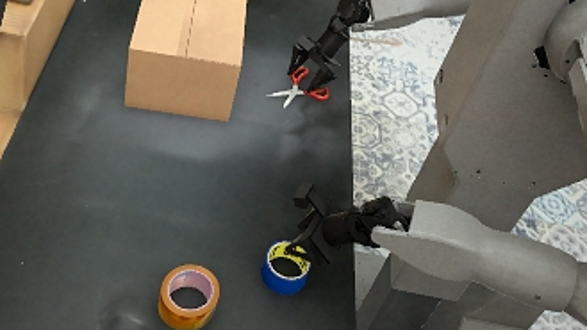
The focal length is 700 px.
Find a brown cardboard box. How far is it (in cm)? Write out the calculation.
Location: (188, 16)
Edges: (133, 31), (242, 48)
Size in the image = √((242 − 133)² + (48 − 31)²) = 110 px
Real size ≈ 23.6 cm
Distance from the camera = focal length × real size / size in the image = 700 × 23.6 / 110 = 150.2 cm
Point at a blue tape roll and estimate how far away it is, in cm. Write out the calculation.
Location: (284, 286)
Edges: (267, 251), (303, 286)
Size in the image = √((303 − 267)² + (286 − 251)²) = 50 px
Real size ≈ 9.4 cm
Distance from the camera = focal length × real size / size in the image = 700 × 9.4 / 50 = 131.6 cm
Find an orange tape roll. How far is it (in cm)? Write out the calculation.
Location: (209, 288)
Edges: (179, 329), (197, 266)
Size in the image = √((197 − 179)² + (329 − 266)²) = 66 px
Real size ≈ 11.1 cm
Distance from the camera = focal length × real size / size in the image = 700 × 11.1 / 66 = 117.7 cm
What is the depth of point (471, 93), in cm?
113.1
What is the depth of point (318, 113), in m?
1.705
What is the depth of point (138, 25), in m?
1.518
